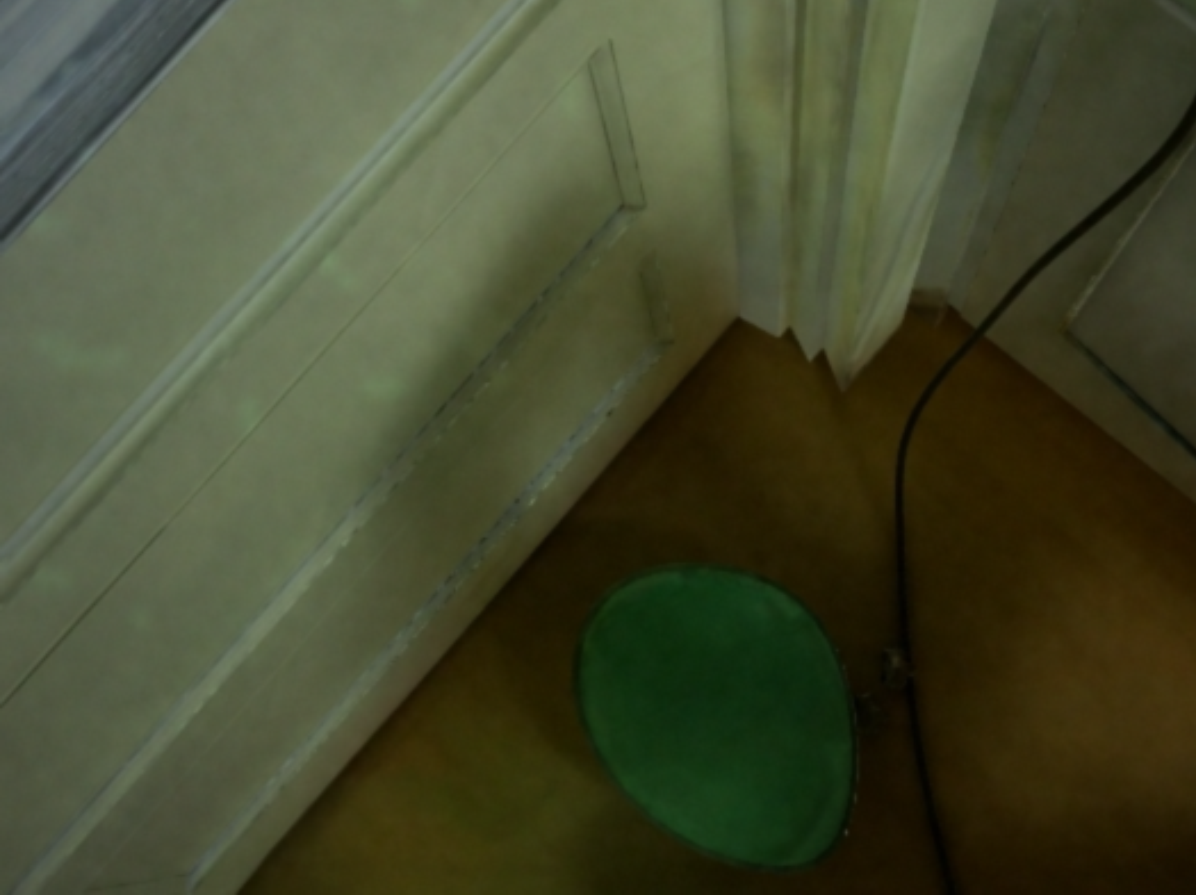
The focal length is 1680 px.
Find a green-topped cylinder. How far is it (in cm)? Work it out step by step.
Position in the image: (736, 729)
Endpoints: (715, 571), (715, 851)
Size in the image = 851 − 571 = 280 px
True size ≈ 24.0 cm
Depth = focal length × true size ÷ size in the image = 1680 × 24.0 ÷ 280 = 144.0 cm
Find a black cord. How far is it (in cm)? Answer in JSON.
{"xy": [1067, 237], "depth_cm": 113.6}
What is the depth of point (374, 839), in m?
1.667
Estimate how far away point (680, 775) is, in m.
1.444
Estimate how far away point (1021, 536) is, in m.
1.711
